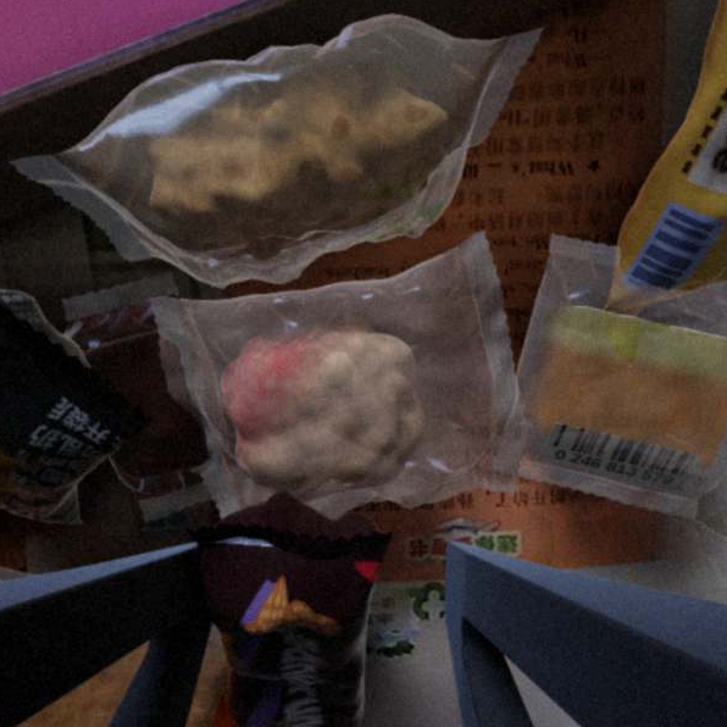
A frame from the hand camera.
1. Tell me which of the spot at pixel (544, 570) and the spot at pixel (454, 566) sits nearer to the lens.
The spot at pixel (544, 570), I think.
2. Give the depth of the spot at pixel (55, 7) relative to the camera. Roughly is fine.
Approximately 10 centimeters.
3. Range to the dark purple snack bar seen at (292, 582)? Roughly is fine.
Its depth is about 8 centimeters.
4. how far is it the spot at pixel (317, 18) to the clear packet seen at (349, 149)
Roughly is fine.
2 centimeters or so.
